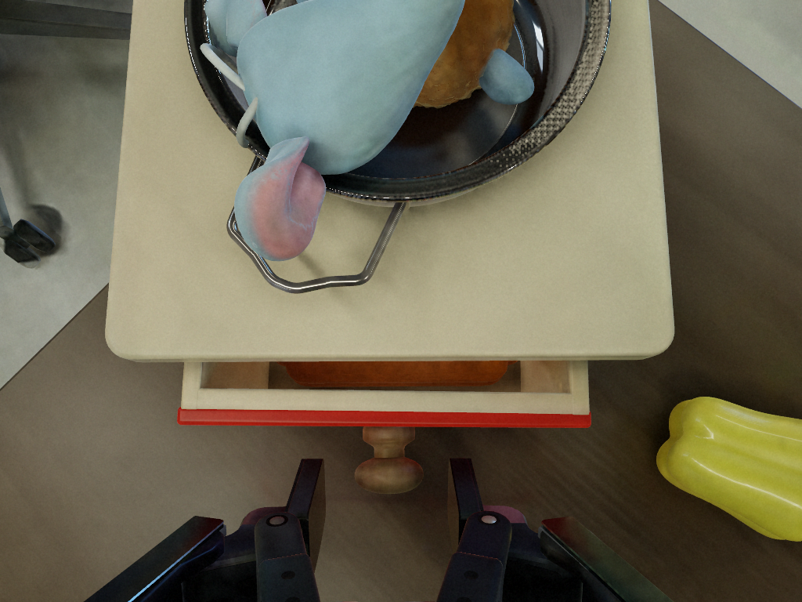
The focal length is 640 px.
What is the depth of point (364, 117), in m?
0.128
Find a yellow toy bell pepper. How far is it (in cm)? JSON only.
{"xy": [719, 437], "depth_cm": 23.3}
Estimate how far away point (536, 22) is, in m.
0.178
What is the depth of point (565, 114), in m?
0.143
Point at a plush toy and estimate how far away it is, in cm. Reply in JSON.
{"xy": [428, 54], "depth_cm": 12.6}
